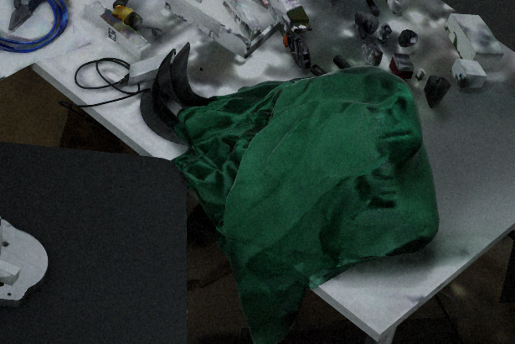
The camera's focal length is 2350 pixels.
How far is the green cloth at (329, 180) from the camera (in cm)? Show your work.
Actual size: about 42.1 cm
Endpoints: (215, 232), (422, 138)
Apparent size = sqrt((422 - 215)^2 + (232 - 138)^2) = 227 px
Depth = focal length * actual size / apparent size = 2350 * 42.1 / 227 = 435.8 cm
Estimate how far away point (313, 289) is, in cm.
430.4
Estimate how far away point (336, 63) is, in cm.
468.3
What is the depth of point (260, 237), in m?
4.323
